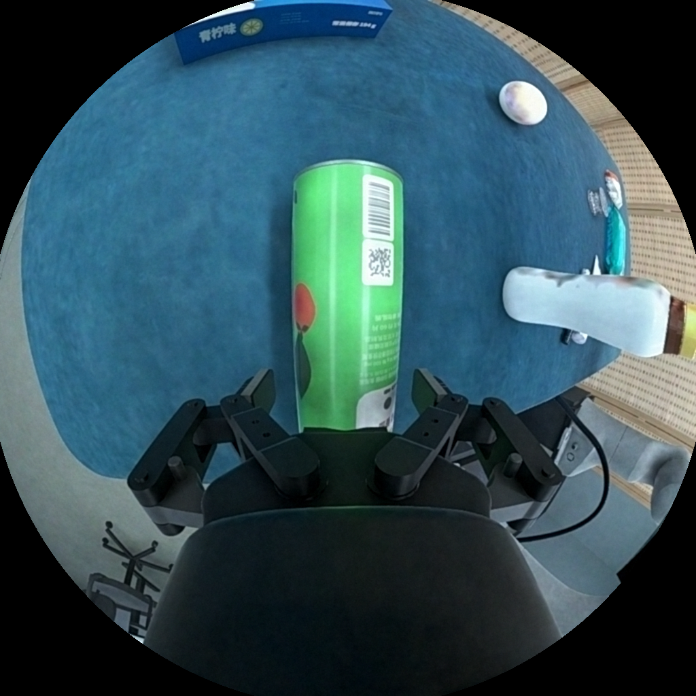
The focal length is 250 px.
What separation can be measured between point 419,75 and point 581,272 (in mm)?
386

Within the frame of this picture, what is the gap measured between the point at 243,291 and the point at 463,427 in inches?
6.21

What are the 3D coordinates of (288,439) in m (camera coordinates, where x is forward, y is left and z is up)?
(0.069, 0.018, -0.027)

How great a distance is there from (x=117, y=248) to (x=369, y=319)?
0.194 metres

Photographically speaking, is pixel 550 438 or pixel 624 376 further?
pixel 624 376

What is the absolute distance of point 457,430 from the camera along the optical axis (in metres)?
0.101

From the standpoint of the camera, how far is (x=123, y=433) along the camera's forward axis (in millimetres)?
152

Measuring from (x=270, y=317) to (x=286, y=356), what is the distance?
31 millimetres

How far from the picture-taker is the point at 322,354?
0.408ft

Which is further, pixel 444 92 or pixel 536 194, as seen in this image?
pixel 536 194

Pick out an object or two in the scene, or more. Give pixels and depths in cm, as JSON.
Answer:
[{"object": "teal tissue pack", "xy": [611, 258], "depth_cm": 29.0}, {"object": "white bottle", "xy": [618, 313], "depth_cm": 10.6}, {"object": "green can", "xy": [332, 386], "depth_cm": 12.7}]

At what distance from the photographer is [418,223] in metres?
0.182

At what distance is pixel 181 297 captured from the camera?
5.78 inches

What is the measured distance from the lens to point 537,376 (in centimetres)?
29.2

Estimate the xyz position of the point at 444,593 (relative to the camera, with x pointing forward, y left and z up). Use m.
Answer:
(0.015, -0.010, -0.025)

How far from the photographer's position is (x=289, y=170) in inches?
5.70

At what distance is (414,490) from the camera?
0.056 m

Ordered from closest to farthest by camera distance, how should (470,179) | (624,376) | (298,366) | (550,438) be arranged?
(298,366) → (470,179) → (550,438) → (624,376)
